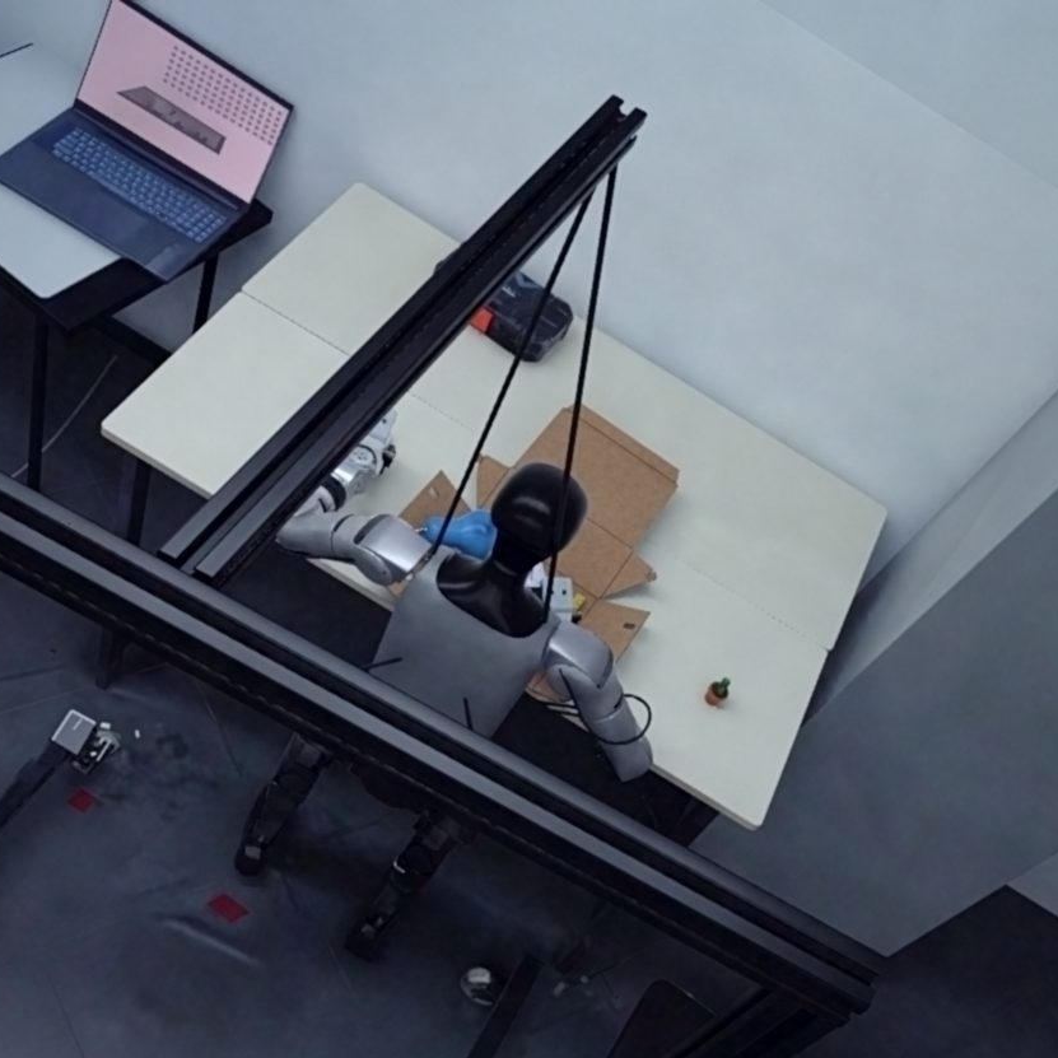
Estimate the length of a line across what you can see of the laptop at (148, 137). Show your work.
Actual size ≈ 43.0 cm
Edges: (86, 235), (207, 48)
Size in pixels = √((207 − 86)² + (235 − 48)²) = 223 px
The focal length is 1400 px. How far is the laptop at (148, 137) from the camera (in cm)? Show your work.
Distance = focal length × actual size ÷ size in pixels = 1400 × 43.0 ÷ 223 = 270.0 cm
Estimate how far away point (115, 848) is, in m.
2.623
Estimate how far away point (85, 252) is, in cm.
257.5
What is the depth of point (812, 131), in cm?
225.9
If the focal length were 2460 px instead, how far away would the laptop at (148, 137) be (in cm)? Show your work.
Distance = focal length × actual size ÷ size in pixels = 2460 × 43.0 ÷ 223 = 474.3 cm
